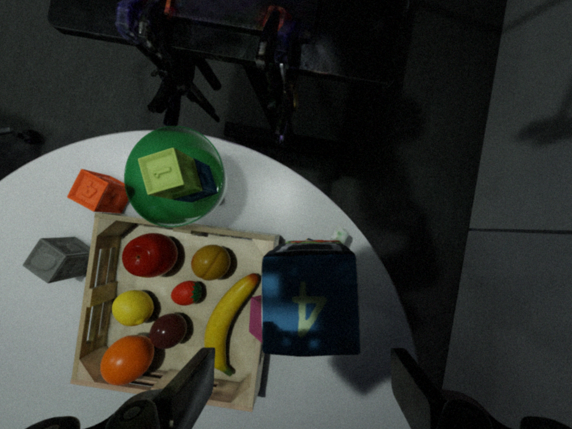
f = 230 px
[request] I'd like to know the width of the blue block seen at x=292, y=322.
A) 34.4 centimeters
B) 16.2 centimeters
C) 72.9 centimeters
D) 7.7 centimeters
[reply] D
[request] how far is it the blue block seen at x=292, y=322 to the red fruit seen at x=146, y=260
A) 30.1 centimeters
B) 57.0 centimeters
C) 15.9 centimeters
[reply] A
[request] Report the depth value at the swivel chair seen at x=27, y=134.
A) 62.4 centimeters
B) 114.5 centimeters
[reply] B
[request] I'd like to know which is nearer the camera: the grey block seen at x=51, y=263 or the blue block seen at x=292, y=322.
A) the blue block
B) the grey block
[reply] A
